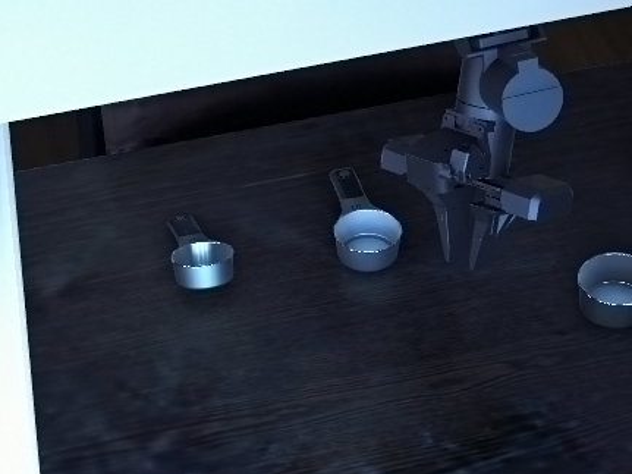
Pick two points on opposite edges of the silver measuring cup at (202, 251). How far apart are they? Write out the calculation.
Physical size ~ 5.8 cm
Edges: (171, 254), (233, 249)
Size in the image = sqrt((233 - 171)**2 + (254 - 249)**2) = 62 px
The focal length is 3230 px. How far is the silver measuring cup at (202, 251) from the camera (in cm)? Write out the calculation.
Distance from the camera = focal length * physical size / size in the image = 3230 * 5.8 / 62 = 302.2 cm
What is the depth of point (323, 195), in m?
3.16
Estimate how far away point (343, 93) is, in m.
3.31
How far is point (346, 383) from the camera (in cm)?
296.8
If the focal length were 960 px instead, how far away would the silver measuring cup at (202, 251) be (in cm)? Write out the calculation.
Distance from the camera = focal length * physical size / size in the image = 960 * 5.8 / 62 = 89.8 cm
